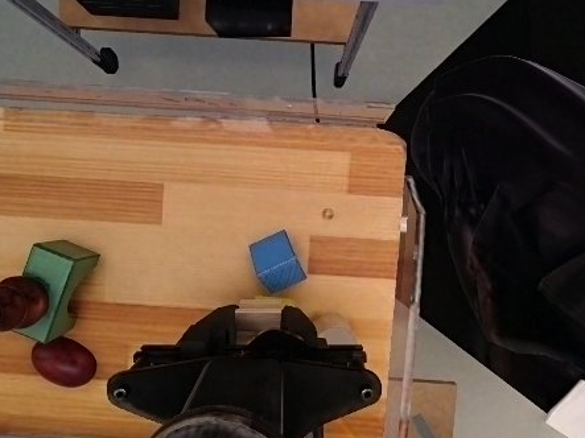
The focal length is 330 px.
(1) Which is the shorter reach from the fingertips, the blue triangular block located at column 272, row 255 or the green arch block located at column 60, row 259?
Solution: the blue triangular block
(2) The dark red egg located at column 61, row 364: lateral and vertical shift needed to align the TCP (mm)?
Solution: left 143 millimeters / down 45 millimeters
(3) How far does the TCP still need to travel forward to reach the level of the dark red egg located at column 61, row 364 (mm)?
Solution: 39 millimeters
